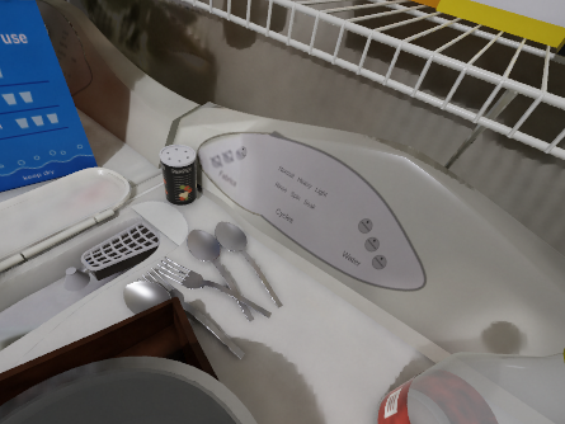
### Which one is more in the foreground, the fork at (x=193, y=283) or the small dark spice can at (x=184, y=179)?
The fork.

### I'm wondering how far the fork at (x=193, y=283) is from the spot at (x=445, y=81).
Approx. 553 millimetres.

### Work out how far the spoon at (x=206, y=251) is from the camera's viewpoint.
Approx. 430 millimetres.

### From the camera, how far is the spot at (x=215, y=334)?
Approx. 341 millimetres.

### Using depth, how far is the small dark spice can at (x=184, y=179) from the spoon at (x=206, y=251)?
Approx. 116 millimetres.

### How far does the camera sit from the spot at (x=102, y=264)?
Approx. 403 millimetres.

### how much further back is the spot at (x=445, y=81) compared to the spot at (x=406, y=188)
Approx. 194 millimetres.

